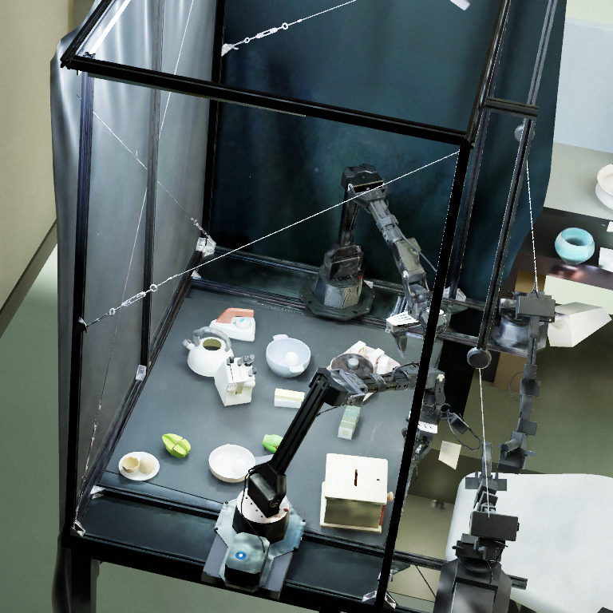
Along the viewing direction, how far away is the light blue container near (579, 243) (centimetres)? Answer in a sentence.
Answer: Seen from the camera, the light blue container near (579, 243) lies at a depth of 474cm.
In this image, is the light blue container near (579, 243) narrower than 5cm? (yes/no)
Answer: no
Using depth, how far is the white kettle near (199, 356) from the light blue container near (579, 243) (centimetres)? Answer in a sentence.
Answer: The Euclidean distance from the white kettle near (199, 356) to the light blue container near (579, 243) measures 132cm.
